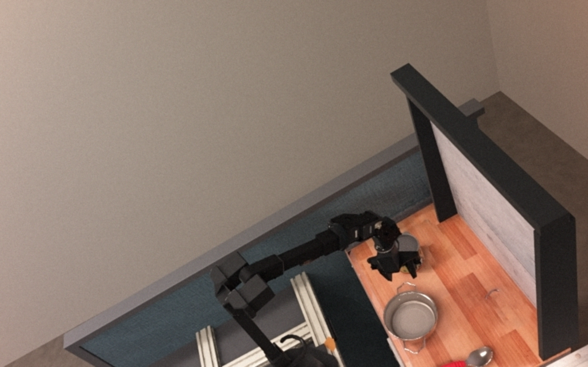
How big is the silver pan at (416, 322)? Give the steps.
True size: about 10.8 cm
Edges: (389, 300), (430, 334)
Size in the image = sqrt((430 - 389)^2 + (334 - 300)^2) = 53 px
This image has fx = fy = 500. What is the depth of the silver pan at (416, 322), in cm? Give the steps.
Distance = focal length * true size / size in the image = 500 * 10.8 / 53 = 101.9 cm
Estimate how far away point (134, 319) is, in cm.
111.7
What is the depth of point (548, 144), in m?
2.25
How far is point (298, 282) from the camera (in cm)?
118.8
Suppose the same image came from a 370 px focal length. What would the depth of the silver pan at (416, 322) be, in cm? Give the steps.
Distance = focal length * true size / size in the image = 370 * 10.8 / 53 = 75.4 cm
